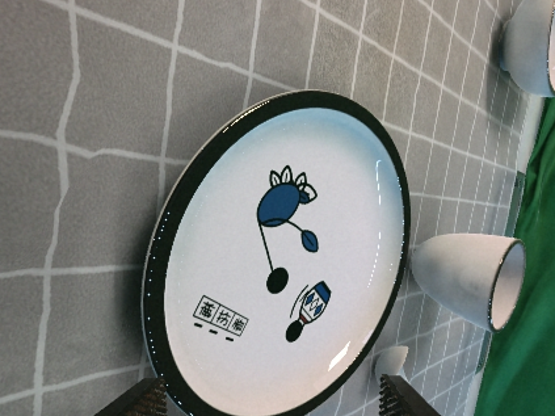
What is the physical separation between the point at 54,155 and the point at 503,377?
23.67 inches

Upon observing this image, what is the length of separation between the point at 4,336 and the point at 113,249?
4.5 cm

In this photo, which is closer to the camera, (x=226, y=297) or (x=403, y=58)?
(x=226, y=297)

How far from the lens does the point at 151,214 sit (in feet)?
0.494

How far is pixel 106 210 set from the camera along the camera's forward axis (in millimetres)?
140

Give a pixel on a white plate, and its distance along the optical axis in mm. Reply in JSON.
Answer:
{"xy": [303, 257], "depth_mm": 203}

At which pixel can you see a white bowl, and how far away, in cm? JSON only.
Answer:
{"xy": [537, 42], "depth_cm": 28.9}

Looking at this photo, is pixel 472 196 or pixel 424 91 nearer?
pixel 424 91

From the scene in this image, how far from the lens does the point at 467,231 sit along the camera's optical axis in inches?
14.47

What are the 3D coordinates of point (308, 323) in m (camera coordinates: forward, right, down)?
(0.216, 0.021, 0.075)

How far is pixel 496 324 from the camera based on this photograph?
0.852 feet

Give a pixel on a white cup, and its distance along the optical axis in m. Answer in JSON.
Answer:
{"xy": [449, 269], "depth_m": 0.255}

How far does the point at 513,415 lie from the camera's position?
18.24 inches

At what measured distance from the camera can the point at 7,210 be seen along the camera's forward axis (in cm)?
12.1

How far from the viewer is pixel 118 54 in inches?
5.24

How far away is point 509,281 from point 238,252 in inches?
9.82

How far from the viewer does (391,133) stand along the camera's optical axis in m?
0.249

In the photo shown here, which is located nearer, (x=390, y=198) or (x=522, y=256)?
(x=390, y=198)

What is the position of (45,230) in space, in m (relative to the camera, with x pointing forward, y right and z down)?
(0.129, -0.084, 0.008)

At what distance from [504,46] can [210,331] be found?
38.6 centimetres
